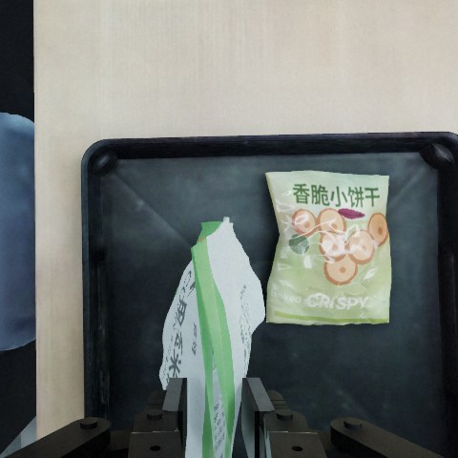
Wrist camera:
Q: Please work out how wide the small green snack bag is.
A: around 3.2 inches
